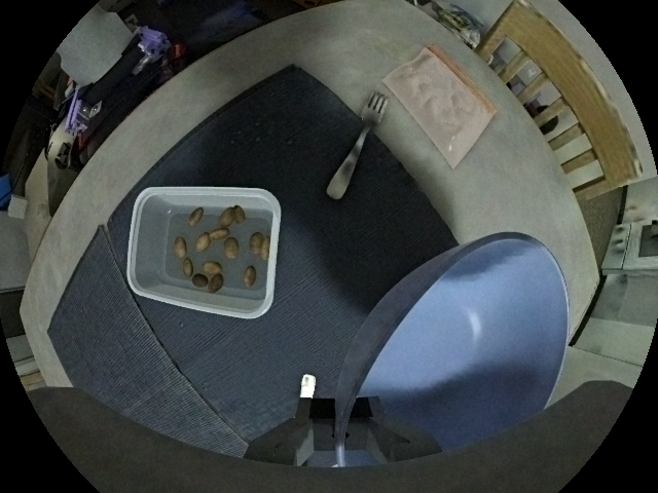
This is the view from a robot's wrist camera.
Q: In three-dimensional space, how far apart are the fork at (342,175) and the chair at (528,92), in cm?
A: 48.0cm
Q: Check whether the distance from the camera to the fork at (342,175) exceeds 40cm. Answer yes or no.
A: No
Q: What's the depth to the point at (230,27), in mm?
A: 262mm
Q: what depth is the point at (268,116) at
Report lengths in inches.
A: 8.9in
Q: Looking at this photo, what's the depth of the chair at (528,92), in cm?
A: 27.5cm
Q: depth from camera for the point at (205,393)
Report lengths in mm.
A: 202mm
